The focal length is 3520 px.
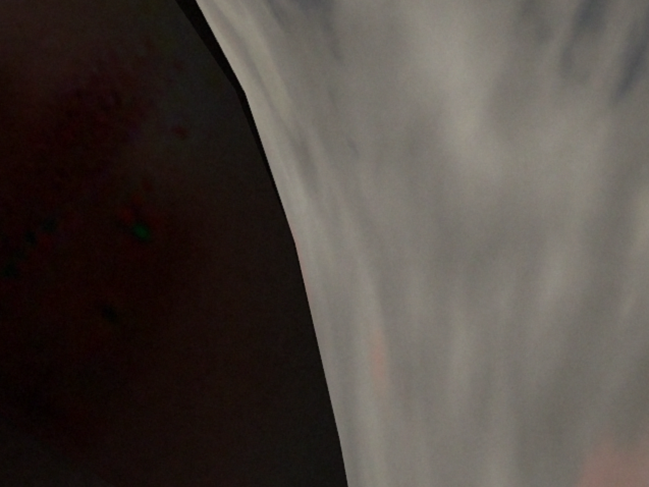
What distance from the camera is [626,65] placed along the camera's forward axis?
51.7 cm

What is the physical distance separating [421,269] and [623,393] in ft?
0.13

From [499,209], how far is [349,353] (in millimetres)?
34

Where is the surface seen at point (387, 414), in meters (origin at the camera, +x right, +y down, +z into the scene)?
(0.010, 0.027, 0.550)

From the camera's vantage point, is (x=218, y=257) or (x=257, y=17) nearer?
(x=257, y=17)

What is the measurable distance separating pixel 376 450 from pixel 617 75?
2.98 inches

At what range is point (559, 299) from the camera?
0.54 m

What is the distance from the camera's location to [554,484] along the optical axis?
1.834ft

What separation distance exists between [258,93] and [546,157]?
1.74 inches

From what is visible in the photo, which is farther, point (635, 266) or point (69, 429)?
point (69, 429)

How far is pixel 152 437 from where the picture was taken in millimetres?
635

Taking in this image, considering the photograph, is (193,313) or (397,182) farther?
(193,313)

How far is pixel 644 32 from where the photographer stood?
1.685 feet

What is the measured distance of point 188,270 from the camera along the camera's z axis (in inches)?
24.03

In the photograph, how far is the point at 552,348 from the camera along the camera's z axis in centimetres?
54.6

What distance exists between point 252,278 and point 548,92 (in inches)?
3.91

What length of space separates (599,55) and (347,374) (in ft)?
0.22

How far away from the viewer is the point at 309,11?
0.52m

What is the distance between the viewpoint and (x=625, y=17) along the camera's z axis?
0.51 metres

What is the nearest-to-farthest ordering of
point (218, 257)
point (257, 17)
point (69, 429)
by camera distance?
point (257, 17) → point (218, 257) → point (69, 429)

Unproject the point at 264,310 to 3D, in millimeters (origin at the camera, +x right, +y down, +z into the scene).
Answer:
(-10, 12, 607)

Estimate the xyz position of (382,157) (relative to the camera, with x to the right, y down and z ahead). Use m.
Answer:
(0.009, -0.013, 0.529)

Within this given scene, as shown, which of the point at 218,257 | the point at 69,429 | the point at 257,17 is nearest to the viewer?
the point at 257,17
